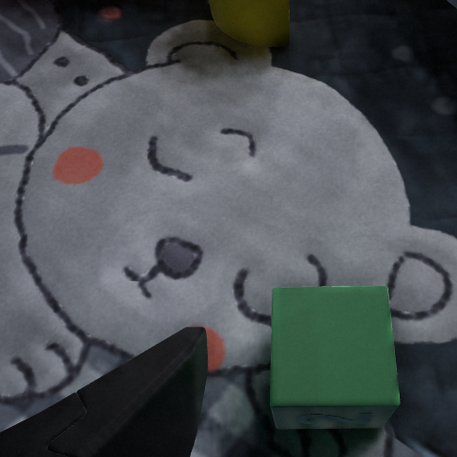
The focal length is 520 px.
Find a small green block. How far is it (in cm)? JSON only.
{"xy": [335, 369], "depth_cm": 11.8}
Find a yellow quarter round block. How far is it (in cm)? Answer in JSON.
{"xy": [259, 6], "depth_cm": 19.9}
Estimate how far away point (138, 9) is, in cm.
22.6
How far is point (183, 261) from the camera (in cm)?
16.4
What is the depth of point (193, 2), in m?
0.230
